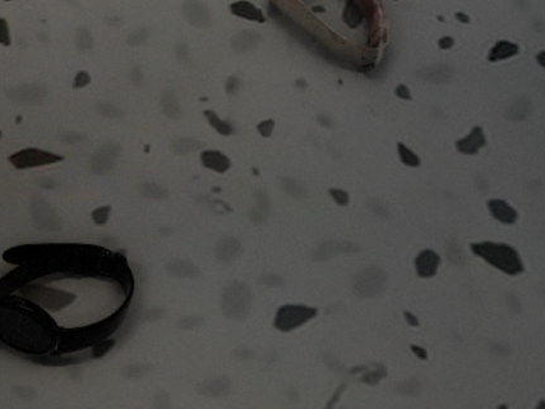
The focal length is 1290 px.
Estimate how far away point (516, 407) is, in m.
0.58
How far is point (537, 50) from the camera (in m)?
0.69
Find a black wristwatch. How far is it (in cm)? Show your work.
Pixel: (9, 318)
Endpoints: (56, 242), (56, 354)
Apparent size = 354 - 242 = 112 px
Actual size ~ 5.1 cm
Depth = focal length * actual size / apparent size = 1290 * 5.1 / 112 = 58.7 cm
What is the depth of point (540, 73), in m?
0.68
